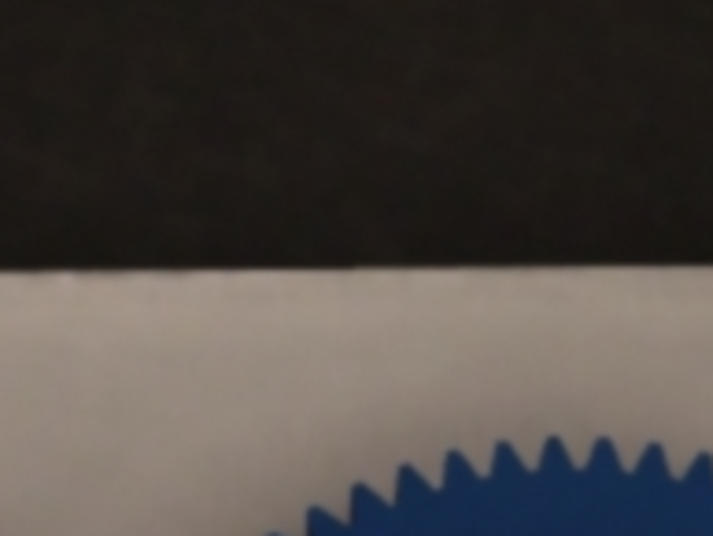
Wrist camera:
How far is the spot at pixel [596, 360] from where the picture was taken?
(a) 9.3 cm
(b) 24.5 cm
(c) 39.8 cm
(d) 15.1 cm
d
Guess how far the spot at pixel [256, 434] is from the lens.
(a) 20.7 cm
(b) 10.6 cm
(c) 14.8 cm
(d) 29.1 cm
c
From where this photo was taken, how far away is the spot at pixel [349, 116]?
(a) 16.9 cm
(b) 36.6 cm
a
